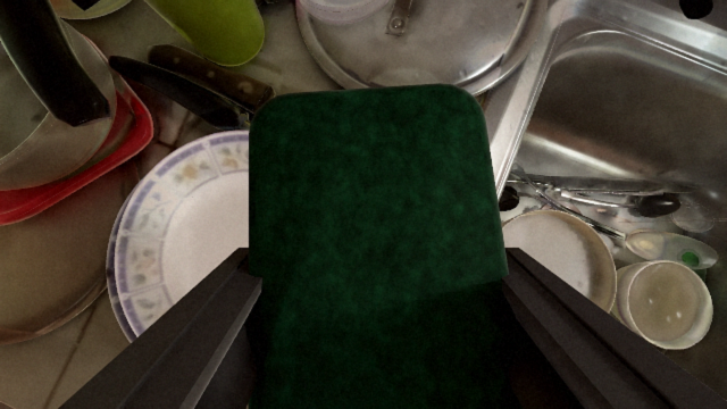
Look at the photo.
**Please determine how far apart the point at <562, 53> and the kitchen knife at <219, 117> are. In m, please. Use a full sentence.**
Measured in 3D, the distance from the point at <562, 53> to the kitchen knife at <219, 117> is 0.351 m.

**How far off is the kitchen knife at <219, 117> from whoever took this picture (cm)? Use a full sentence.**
The range from the camera to the kitchen knife at <219, 117> is 20.2 cm.

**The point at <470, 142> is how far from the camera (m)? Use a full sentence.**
From the lens, the point at <470, 142> is about 0.063 m away.

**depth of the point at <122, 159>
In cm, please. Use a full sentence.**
The depth of the point at <122, 159> is 20.5 cm.

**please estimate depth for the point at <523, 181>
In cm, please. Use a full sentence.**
Along the camera's viewing axis, the point at <523, 181> is 36.8 cm out.

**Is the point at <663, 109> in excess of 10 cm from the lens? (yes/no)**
Yes

